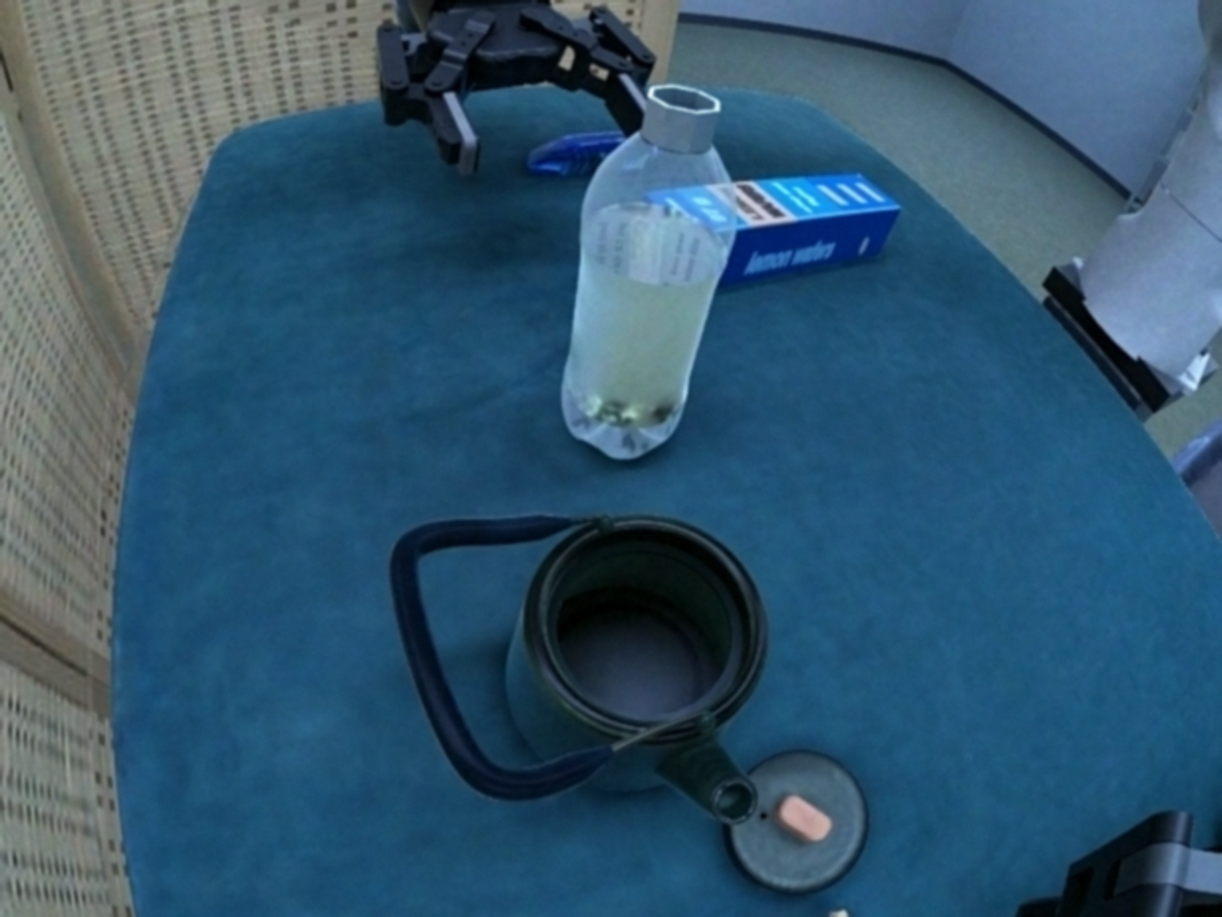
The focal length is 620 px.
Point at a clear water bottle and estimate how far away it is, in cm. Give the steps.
Location: (624, 309)
Opposite edges: (581, 251), (714, 292)
Span in pixels = sqrt((714 - 581)^2 + (292 - 251)^2) = 139 px
True span: about 5.2 cm
Distance from the camera = focal length * true span / span in pixels = 620 * 5.2 / 139 = 23.2 cm
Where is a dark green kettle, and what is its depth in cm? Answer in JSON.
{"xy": [630, 647], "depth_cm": 24.0}
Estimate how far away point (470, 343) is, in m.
0.339
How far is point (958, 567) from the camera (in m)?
0.289
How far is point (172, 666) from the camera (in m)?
0.209
